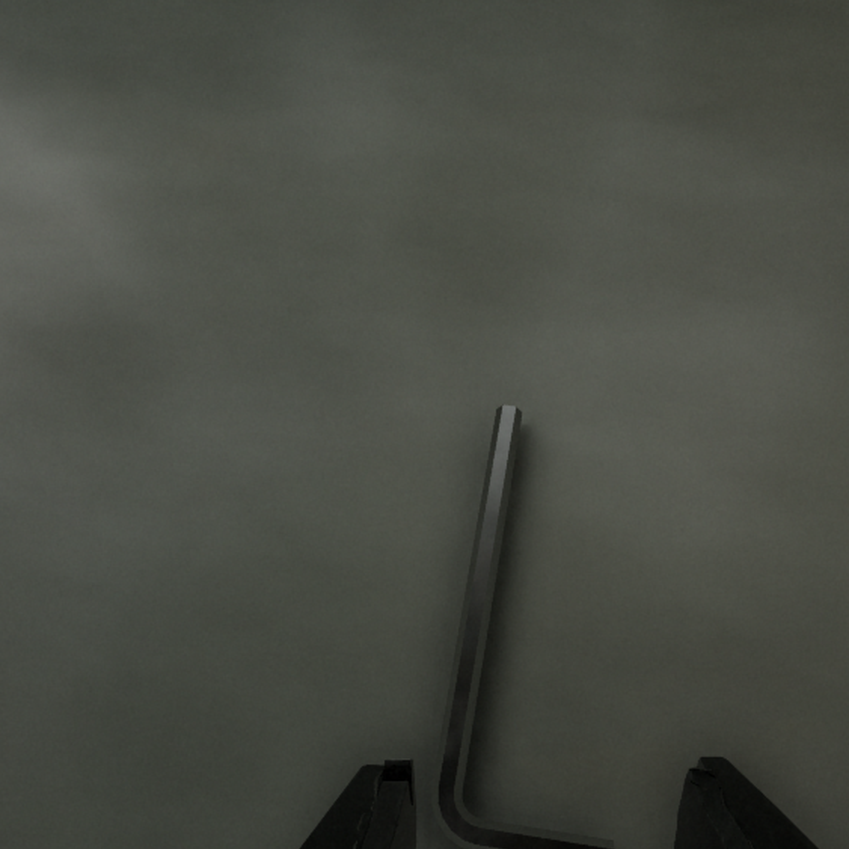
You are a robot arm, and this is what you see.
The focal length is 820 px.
### What's the fingertip-to-target distance if the target is the silver hex key, in meters?
0.04 meters

### what's the in-plane offset to point column 578, row 153 from the tool tip's line
Measure in meters.
0.01 meters to the right, then 0.05 meters up

